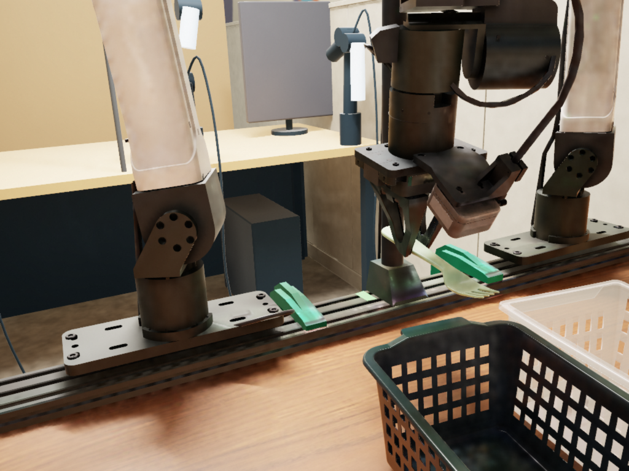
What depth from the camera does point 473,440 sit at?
42.7 centimetres

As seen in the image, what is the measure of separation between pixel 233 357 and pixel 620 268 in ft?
1.717

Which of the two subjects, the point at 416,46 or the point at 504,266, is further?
the point at 504,266

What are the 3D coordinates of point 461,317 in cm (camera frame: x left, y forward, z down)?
(-11.0, 42.5, 6.2)

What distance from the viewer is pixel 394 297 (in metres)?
0.621

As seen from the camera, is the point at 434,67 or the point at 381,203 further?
the point at 381,203

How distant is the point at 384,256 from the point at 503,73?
252 millimetres

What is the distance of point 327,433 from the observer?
17.65 inches

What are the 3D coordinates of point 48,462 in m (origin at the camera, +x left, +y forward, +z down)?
(0.200, 0.429, 0.172)

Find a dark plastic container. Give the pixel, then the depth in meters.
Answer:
(425, 446), 0.328 meters

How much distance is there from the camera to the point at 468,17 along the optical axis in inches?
17.77

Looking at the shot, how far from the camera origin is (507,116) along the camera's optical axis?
1.570 metres

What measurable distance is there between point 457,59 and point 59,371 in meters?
0.440

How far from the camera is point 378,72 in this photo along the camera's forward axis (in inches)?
83.08

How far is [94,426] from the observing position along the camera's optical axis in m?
0.469

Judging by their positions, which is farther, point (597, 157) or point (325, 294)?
point (325, 294)

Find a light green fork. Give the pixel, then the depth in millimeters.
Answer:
(465,286), 486 millimeters

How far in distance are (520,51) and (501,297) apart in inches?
12.82

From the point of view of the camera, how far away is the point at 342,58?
7.645ft
